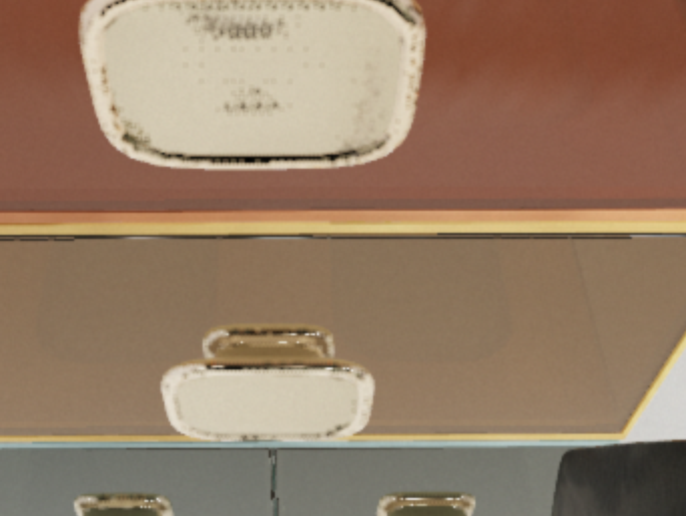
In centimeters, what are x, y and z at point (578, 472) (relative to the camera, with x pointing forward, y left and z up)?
(7.7, -2.1, -1.9)

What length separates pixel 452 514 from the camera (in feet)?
0.711

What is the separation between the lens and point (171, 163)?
0.358 feet

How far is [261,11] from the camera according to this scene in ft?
0.308

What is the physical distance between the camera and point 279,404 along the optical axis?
157mm

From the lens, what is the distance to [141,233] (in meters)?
0.138

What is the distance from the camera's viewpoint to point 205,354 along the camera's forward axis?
0.531ft

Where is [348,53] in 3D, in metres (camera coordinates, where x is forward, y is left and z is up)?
(0.098, 0.000, 0.023)

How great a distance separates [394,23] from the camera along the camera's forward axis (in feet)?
0.314

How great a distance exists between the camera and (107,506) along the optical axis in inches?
8.36

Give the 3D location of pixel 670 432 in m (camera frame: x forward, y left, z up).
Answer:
(0.287, -0.108, -0.058)

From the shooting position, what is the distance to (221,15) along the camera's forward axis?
94mm
